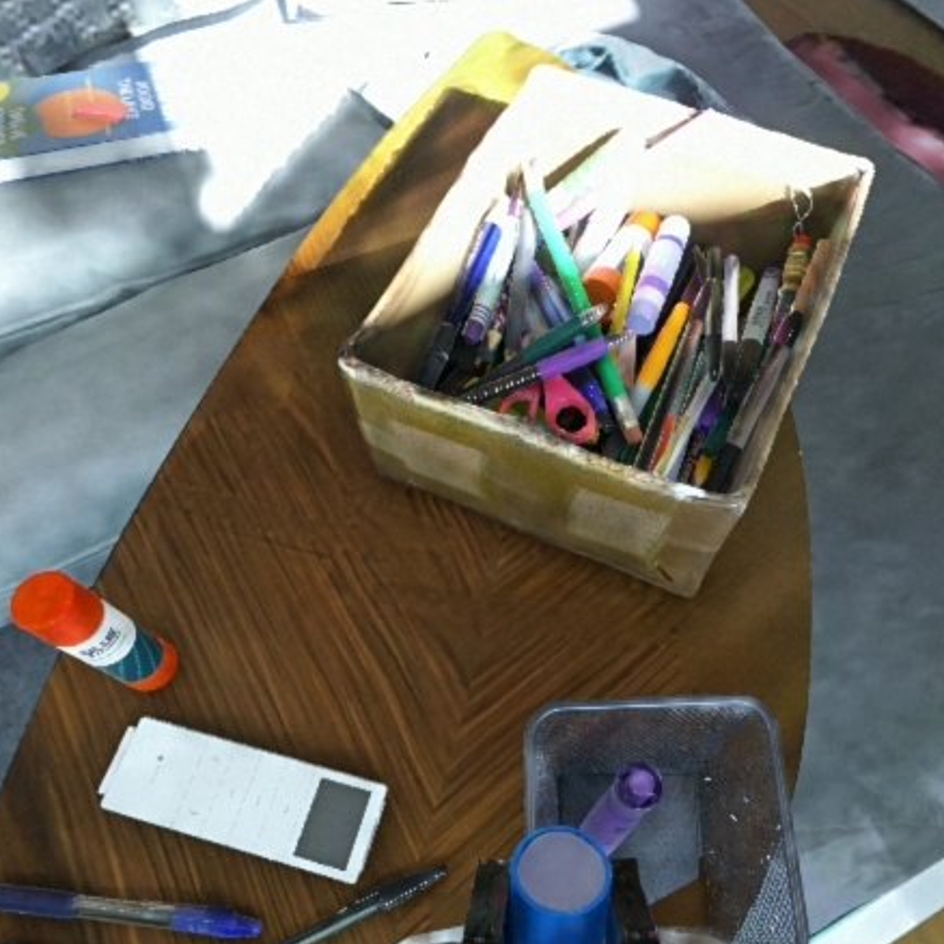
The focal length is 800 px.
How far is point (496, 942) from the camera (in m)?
0.129
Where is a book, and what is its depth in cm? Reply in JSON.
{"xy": [5, 139], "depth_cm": 87.5}
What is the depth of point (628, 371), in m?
0.447
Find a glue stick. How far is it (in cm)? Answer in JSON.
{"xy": [110, 649], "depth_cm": 36.4}
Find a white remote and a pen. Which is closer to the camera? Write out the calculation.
White remote: at (218, 794), depth: about 38.0 cm
Pen: at (785, 335), depth: about 42.3 cm
Depths: 38.0 < 42.3
Answer: white remote
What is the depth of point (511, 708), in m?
0.414
